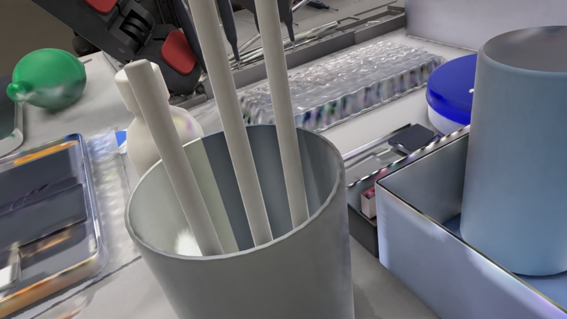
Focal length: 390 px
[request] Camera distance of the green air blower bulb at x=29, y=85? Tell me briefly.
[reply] Close to 0.352m.
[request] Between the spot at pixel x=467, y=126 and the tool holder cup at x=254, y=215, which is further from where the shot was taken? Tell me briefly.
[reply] The spot at pixel x=467, y=126 sits farther back.
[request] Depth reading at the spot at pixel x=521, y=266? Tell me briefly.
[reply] 0.143m, roughly.
